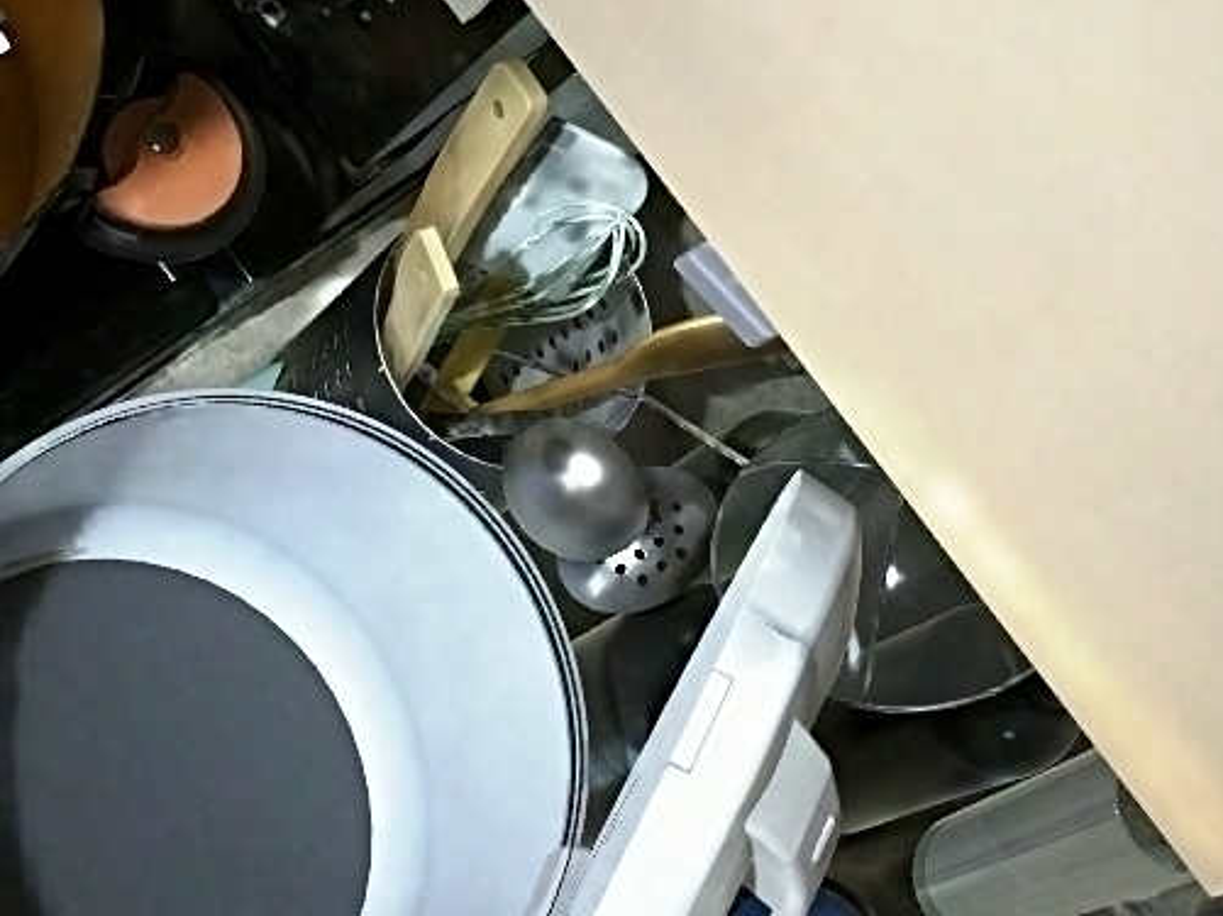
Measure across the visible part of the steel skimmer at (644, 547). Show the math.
Actual size ≈ 6.7 cm
Edge pixels: (588, 607), (705, 483)
Apparent size = √((705 - 588)² + (607 - 483)²) = 170 px
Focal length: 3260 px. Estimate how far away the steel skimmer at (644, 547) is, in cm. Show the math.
Depth = focal length × actual size / apparent size = 3260 × 6.7 / 170 = 128.5 cm
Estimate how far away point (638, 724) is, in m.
1.271
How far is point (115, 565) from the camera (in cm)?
135.7
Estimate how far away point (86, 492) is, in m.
1.322
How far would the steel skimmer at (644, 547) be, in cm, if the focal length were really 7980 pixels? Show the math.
Depth = focal length × actual size / apparent size = 7980 × 6.7 / 170 = 314.5 cm
